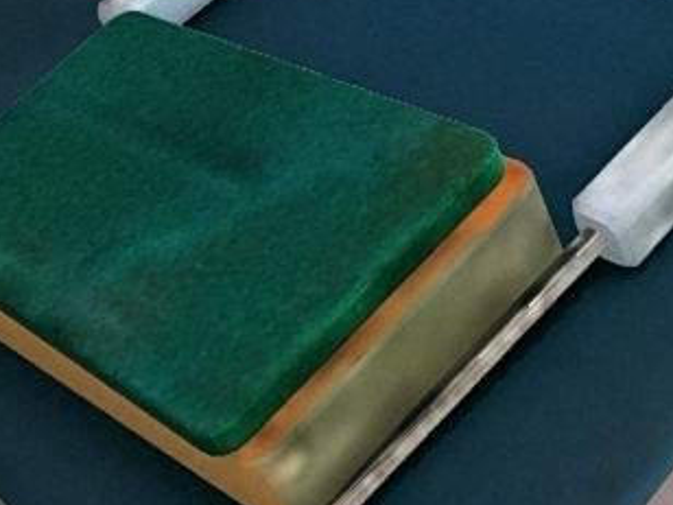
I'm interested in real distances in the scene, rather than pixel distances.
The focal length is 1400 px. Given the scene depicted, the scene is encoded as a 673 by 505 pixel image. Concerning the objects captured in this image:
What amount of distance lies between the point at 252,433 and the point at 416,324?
0.03 metres

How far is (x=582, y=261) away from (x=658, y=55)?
0.194 ft

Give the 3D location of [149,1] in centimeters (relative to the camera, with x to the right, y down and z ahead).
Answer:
(-4.3, -5.8, 32.1)

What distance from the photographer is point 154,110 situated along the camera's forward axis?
255 millimetres

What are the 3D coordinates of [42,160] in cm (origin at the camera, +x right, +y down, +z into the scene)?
(-5.4, -1.7, 25.8)

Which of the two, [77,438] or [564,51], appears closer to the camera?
[77,438]

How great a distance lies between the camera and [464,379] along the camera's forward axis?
0.714 ft

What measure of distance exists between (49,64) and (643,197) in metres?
0.18

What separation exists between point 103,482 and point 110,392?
0.067 ft

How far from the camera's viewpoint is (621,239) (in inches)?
8.73

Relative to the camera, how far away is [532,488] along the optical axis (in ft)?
0.69

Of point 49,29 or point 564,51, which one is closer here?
point 564,51

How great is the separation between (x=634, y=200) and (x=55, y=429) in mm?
112

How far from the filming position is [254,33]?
320mm

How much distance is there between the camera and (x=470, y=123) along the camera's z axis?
270 mm

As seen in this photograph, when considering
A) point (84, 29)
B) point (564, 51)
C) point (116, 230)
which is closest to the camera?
point (116, 230)

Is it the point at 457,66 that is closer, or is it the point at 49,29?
the point at 457,66

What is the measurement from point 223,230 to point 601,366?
6.4cm

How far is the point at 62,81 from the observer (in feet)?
0.90

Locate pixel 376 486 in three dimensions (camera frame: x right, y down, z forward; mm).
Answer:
(6, 35, 214)

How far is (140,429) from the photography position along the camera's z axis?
0.24 metres

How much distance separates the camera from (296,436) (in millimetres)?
202

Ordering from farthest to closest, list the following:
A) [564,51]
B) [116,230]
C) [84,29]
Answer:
[84,29], [564,51], [116,230]
